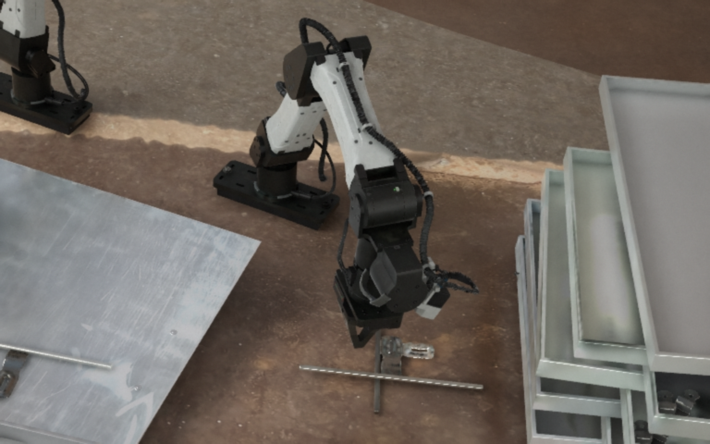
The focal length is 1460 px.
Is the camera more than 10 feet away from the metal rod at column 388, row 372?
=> no
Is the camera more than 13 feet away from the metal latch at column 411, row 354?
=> no
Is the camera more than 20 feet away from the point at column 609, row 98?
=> no
